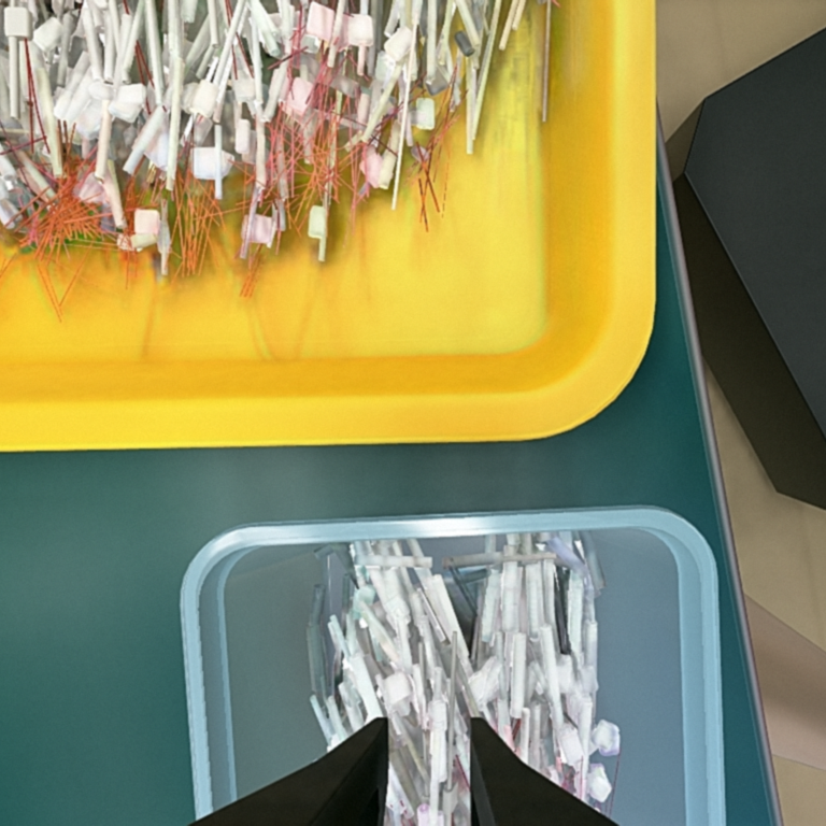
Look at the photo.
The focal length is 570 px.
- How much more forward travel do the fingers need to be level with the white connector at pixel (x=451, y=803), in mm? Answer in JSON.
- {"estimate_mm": 35}
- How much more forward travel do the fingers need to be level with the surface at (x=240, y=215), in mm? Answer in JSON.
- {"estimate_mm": 61}
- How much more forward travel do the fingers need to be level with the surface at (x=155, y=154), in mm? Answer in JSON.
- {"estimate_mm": 40}
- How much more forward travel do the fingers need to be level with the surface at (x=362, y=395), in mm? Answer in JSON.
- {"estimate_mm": 30}
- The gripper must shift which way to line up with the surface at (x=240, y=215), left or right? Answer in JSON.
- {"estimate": "left"}
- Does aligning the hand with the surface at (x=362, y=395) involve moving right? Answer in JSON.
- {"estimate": false}
